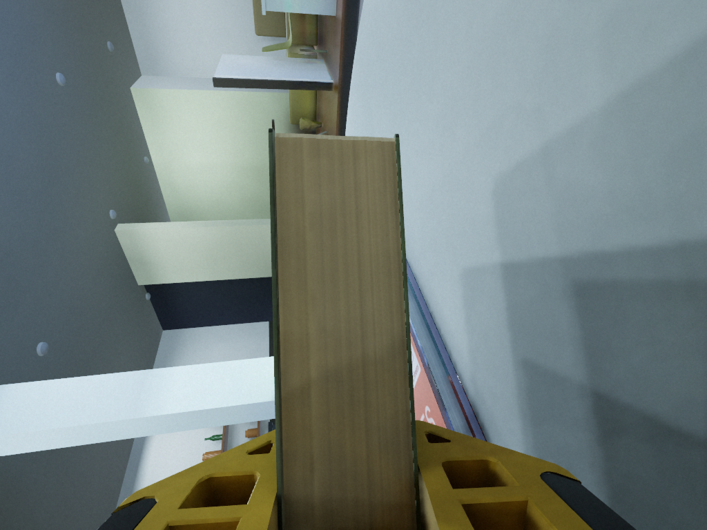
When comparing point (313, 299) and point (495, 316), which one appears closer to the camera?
point (313, 299)

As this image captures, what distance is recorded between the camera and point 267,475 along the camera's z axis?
0.064 metres

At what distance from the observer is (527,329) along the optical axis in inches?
7.65

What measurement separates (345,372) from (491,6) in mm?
235

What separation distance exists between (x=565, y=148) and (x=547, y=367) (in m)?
0.107

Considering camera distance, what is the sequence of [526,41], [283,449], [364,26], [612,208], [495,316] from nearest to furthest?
1. [283,449]
2. [612,208]
3. [526,41]
4. [495,316]
5. [364,26]

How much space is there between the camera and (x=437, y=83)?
280 millimetres

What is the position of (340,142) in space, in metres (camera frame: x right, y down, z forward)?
(-0.002, -0.023, 0.067)

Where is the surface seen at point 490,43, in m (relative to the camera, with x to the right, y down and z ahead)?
(0.080, -0.130, 0.209)

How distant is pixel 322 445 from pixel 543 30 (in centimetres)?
20.2

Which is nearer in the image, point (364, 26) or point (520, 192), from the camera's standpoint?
point (520, 192)

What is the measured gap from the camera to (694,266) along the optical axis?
0.114 m

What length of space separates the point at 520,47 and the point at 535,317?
14.0 cm

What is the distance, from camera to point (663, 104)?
0.119m

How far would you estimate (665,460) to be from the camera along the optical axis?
127 mm

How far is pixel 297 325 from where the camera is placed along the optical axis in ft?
0.205

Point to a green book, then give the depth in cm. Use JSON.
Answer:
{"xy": [365, 340], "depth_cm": 6.4}

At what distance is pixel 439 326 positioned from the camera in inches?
12.08
